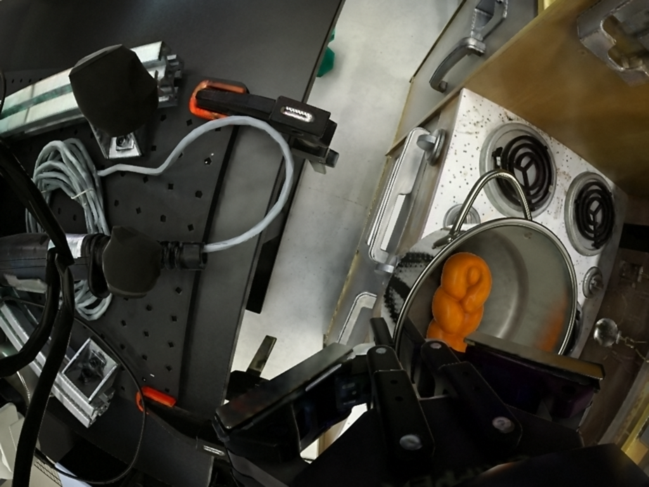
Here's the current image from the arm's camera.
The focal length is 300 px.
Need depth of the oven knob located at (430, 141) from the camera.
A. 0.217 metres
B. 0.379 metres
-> B
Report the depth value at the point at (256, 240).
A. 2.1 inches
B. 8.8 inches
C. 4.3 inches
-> B
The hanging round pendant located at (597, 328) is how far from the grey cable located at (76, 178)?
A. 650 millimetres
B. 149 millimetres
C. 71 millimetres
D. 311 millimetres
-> A
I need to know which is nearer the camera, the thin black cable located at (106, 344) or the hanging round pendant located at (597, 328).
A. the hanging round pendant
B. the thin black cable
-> B
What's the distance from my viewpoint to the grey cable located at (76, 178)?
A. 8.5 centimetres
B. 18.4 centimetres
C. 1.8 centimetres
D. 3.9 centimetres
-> B
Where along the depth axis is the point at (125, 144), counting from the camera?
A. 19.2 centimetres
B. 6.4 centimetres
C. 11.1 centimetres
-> A
